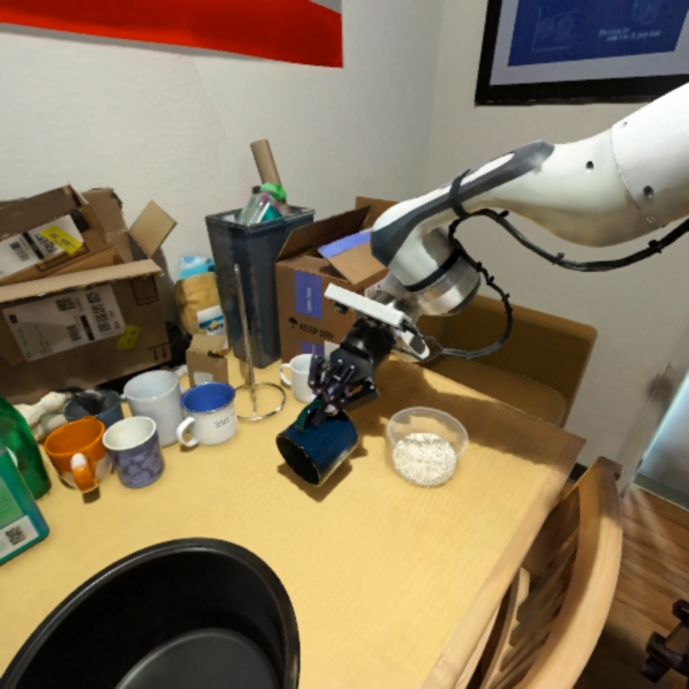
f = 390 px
the blue patterned mug at [120, 443] z-depth = 67.2 cm.
the clear bowl at [405, 460] camera distance = 64.9 cm.
pixel [28, 303] distance from viewpoint = 61.7 cm.
straight-line distance the clear bowl at [405, 460] to the dark mug at [330, 451] = 14.3 cm.
the orange mug at [84, 438] distance from lens = 68.0 cm.
d(the orange mug at [84, 438], pixel [19, 199]) = 42.5 cm.
